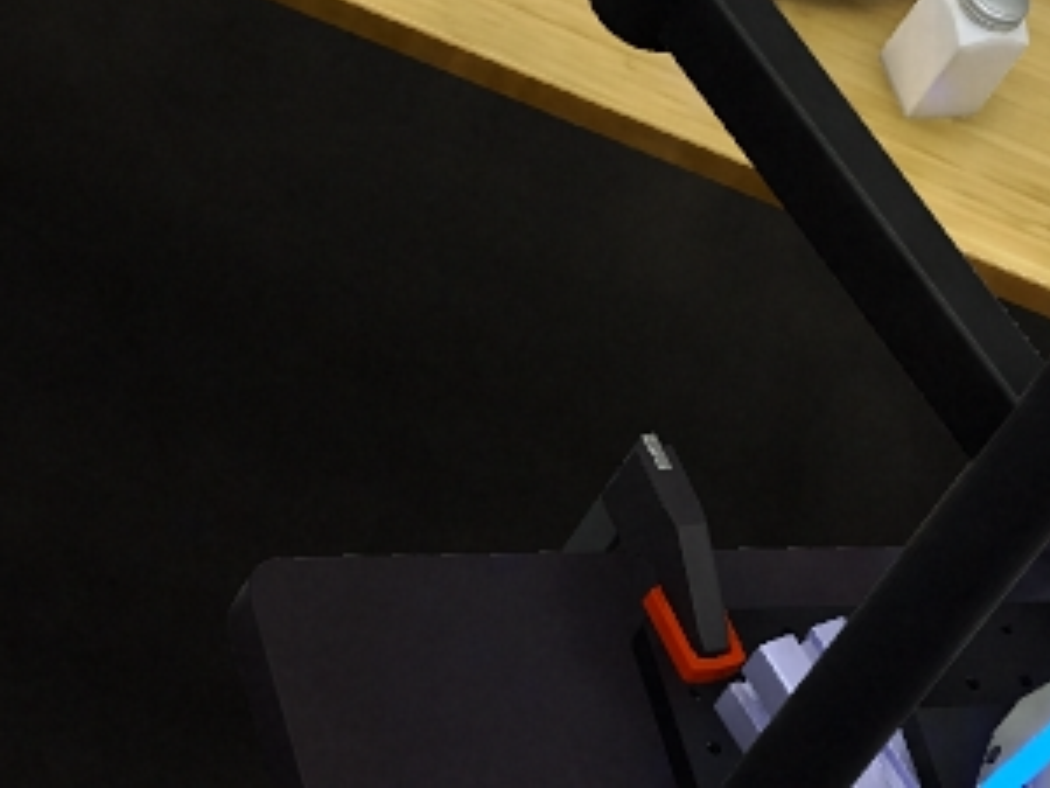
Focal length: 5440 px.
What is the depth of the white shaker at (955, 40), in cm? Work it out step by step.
Physical size ≈ 4.5 cm
Opposite edges: (914, 9), (1001, 76)
Apparent size = √((1001 − 914)² + (76 − 9)²) = 110 px
Distance from the camera = focal length × physical size / apparent size = 5440 × 4.5 / 110 = 222.5 cm
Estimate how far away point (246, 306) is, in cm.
313.9
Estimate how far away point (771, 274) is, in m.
3.340
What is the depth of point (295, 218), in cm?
319.8
